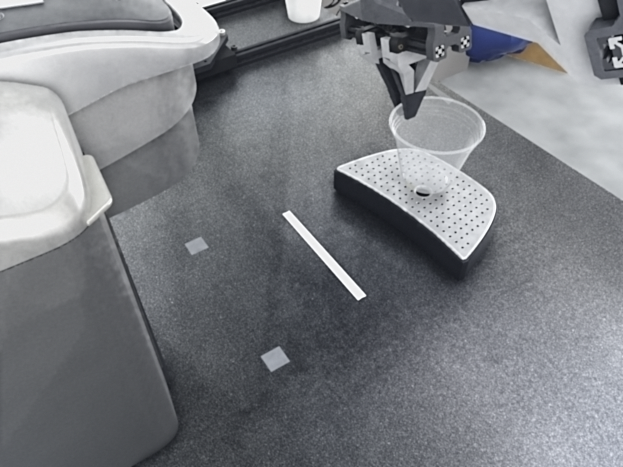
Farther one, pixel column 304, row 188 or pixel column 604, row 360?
pixel column 304, row 188
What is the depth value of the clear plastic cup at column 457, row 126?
0.628 m
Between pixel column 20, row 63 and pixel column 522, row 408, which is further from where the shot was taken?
pixel column 522, row 408
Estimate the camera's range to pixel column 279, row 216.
0.670 m
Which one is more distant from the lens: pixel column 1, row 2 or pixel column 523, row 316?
pixel column 523, row 316
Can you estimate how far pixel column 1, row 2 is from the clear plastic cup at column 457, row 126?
0.456 m
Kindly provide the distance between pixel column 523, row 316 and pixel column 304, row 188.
0.289 m
